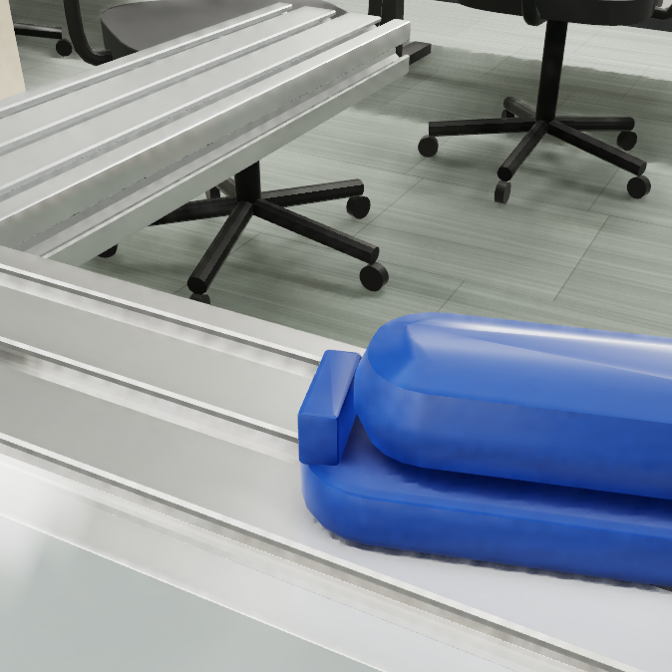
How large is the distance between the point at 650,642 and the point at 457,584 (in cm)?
3.5

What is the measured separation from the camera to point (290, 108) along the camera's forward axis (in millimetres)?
464

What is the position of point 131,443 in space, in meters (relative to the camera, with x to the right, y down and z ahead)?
(-0.044, 0.023, 0.200)

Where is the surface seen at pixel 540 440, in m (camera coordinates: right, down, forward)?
(0.035, 0.018, 0.153)

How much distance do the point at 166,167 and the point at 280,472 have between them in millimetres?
210

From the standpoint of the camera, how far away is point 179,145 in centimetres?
37.4

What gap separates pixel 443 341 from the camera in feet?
0.544

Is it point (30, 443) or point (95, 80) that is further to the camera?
point (95, 80)

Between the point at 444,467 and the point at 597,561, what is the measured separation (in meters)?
0.032

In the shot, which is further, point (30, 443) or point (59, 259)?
point (59, 259)

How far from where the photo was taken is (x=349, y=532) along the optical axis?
169mm

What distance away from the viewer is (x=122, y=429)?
20.4 centimetres

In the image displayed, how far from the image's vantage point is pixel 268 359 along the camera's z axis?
241 mm

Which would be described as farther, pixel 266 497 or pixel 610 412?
pixel 266 497

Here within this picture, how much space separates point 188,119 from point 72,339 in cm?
17.6

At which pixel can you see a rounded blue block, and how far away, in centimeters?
(588, 487), 15.8 centimeters

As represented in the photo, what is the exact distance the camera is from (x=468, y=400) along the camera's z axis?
0.154 meters

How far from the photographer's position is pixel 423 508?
16.3cm
